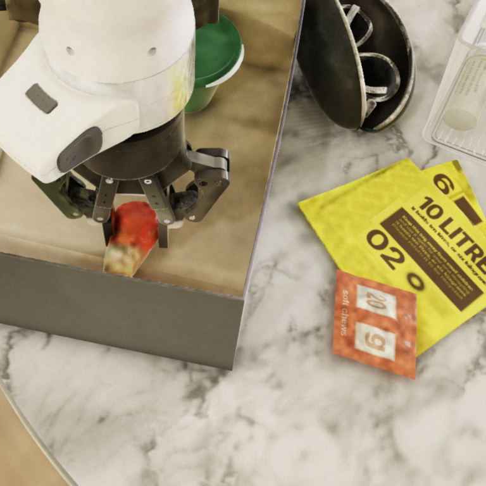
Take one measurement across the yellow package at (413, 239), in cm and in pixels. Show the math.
Physical span ≈ 14.8 cm
Edges: (371, 173), (466, 320)
Span in the image = √((466 − 371)² + (320 − 173)²) = 175 px
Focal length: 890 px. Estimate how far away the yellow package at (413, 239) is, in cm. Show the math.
Depth = focal length × physical span ÷ span in the image = 890 × 14.8 ÷ 175 = 75.3 cm
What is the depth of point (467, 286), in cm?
70.1
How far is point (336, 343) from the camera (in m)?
0.674
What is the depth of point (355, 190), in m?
0.749
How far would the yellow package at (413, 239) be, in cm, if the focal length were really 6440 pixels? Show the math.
Depth = focal length × physical span ÷ span in the image = 6440 × 14.8 ÷ 175 = 544.6 cm
